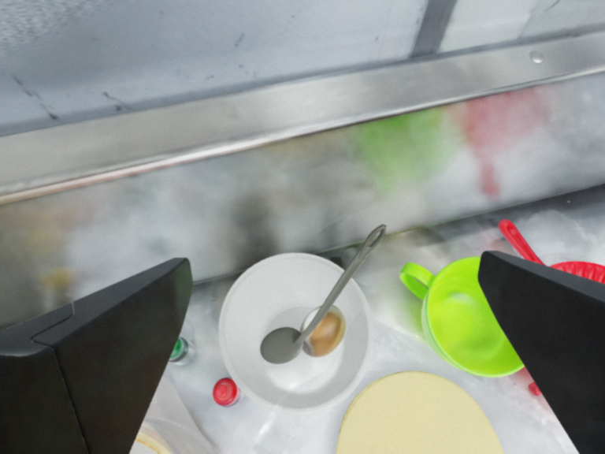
### How far off is the surface at [401, 299] from the metal spoon at [273, 347]?
A. 239 mm
B. 147 mm
C. 387 mm
B

### How far is the metal spoon at [273, 347] from me, looking through this camera?
A. 357 mm
B. 204 mm
A

### What distance is there between the surface at [211, 135] and the surface at [245, 400]?
A. 78 mm
B. 152 mm
C. 295 mm
D. 40 mm
C

### What distance separates the surface at [561, 132] from the camera?
A. 110 mm
B. 465 mm
C. 227 mm
C

### Quick one: the surface at [401, 299] or the surface at [545, 379], which is farther out from the camera?
A. the surface at [545, 379]
B. the surface at [401, 299]
B

### What is the direct line distance between the surface at [37, 205] and the surface at [545, 379]?
A. 347 mm
B. 165 mm
B

